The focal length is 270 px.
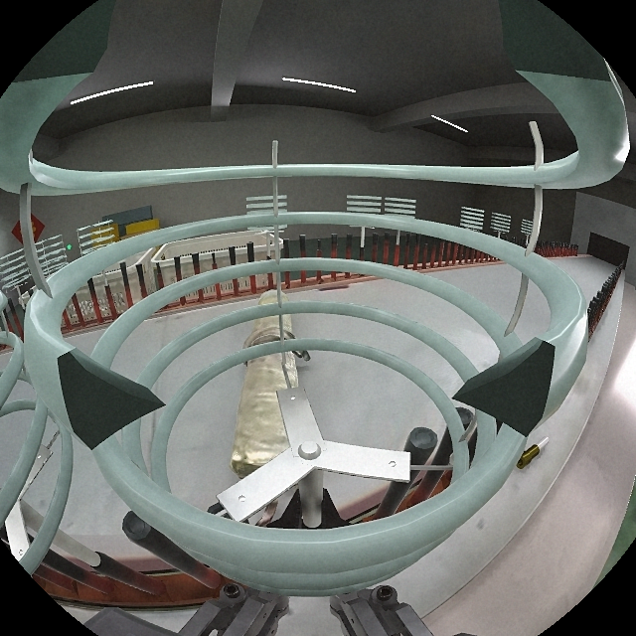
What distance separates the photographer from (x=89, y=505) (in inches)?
6.91

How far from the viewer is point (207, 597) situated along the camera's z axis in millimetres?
120

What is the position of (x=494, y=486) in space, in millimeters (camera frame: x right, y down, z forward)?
(21, 20, 23)

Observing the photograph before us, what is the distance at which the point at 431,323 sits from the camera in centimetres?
60.0

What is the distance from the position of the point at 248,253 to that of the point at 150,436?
0.53 m

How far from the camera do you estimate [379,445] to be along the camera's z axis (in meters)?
0.30

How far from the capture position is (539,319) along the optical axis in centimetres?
61.7

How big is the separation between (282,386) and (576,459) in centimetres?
72.9

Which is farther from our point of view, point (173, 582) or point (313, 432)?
point (173, 582)

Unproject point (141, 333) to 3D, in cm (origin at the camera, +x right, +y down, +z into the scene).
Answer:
(-43.0, 3.8, 55.1)

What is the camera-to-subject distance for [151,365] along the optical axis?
0.07 metres

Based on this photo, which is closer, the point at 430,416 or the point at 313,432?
the point at 313,432

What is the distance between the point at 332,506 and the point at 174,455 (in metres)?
0.27

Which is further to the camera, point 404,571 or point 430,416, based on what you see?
point 430,416

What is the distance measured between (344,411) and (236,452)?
0.569 ft

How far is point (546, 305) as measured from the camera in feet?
2.35

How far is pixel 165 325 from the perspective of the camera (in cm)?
58.9
